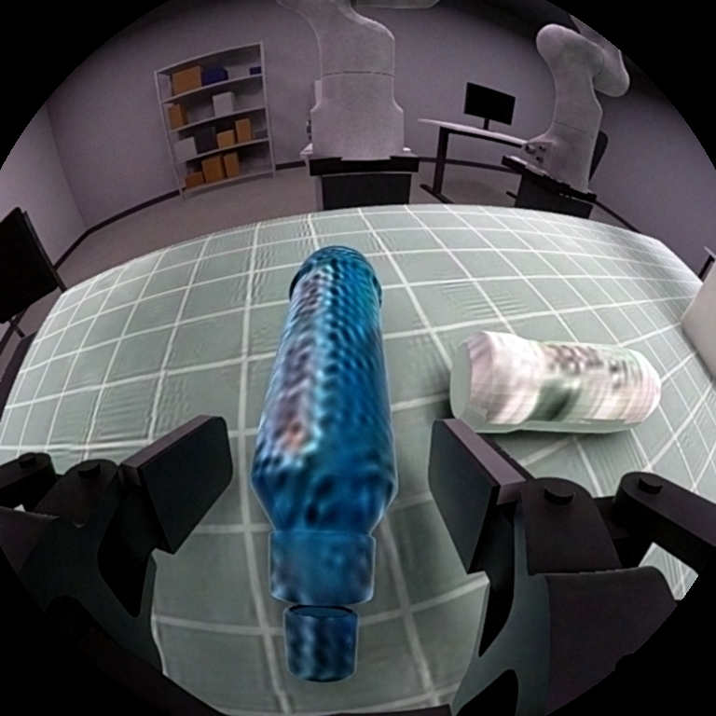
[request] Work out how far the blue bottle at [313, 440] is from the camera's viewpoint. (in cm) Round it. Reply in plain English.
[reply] The blue bottle at [313, 440] sits about 6 cm away.
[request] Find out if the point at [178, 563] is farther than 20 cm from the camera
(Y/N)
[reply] N.
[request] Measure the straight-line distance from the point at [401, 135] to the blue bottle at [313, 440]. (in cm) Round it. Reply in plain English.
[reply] Straight line: 48 cm.
